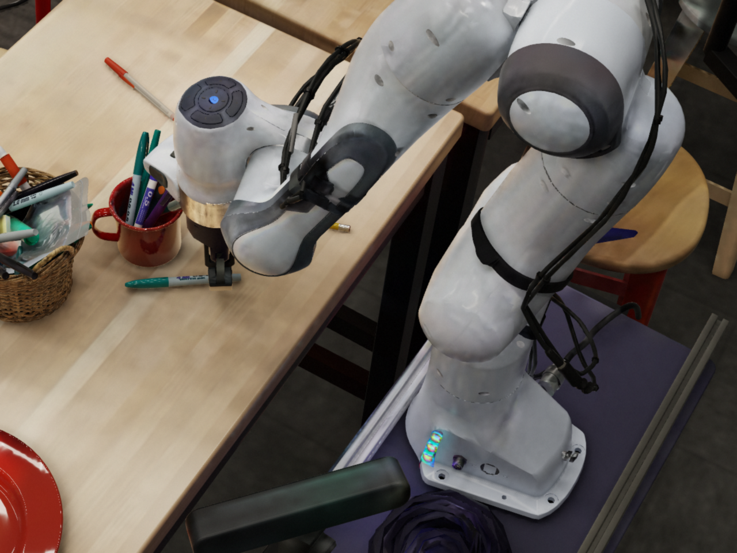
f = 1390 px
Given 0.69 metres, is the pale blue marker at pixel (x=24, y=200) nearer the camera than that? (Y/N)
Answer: N.
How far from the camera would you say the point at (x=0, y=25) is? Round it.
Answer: Around 3.4 metres.
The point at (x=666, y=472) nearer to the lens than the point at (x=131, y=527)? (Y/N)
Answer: N.
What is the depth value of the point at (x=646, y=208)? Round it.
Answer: Around 2.4 metres.
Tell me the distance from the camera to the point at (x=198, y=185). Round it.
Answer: Around 1.5 metres.
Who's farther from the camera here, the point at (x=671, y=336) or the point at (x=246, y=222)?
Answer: The point at (x=671, y=336).
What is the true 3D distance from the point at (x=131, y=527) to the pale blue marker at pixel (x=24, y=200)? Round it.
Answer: Around 0.4 metres.
